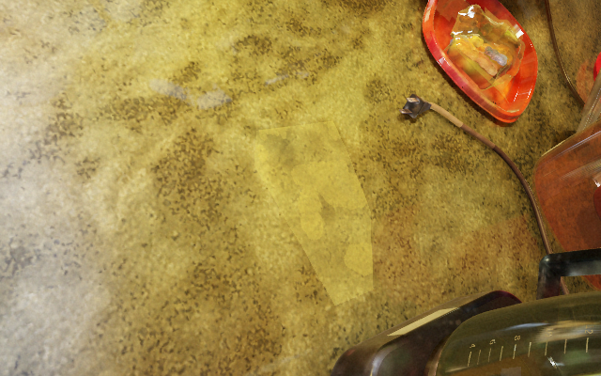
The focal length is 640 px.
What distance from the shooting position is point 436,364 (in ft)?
1.453

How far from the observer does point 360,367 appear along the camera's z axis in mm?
428

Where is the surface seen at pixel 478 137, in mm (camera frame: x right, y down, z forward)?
(177, -50, 636)

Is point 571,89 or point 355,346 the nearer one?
point 355,346

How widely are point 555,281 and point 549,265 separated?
0.043 feet

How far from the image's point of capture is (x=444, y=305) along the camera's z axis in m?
0.514

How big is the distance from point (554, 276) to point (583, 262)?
0.111 ft

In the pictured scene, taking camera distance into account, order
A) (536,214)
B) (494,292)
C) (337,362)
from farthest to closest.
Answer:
1. (536,214)
2. (494,292)
3. (337,362)

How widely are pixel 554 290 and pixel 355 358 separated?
0.168 m

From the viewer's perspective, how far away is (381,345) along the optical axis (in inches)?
17.12

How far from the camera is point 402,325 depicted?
484mm

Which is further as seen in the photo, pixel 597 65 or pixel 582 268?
pixel 597 65

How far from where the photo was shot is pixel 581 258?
0.466 meters

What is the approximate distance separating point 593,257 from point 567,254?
25 mm

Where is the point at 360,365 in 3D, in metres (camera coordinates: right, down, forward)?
(0.040, 0.119, 0.429)

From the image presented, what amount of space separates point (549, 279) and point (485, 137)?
193 millimetres

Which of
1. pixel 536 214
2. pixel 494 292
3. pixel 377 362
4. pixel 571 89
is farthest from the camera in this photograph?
pixel 571 89

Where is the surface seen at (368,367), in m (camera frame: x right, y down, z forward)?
(0.045, 0.118, 0.421)

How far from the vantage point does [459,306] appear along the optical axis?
0.487m

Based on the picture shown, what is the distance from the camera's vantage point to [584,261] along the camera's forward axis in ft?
1.523

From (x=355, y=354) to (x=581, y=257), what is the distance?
18.1 cm

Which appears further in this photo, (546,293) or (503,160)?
(503,160)

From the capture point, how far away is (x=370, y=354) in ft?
1.412
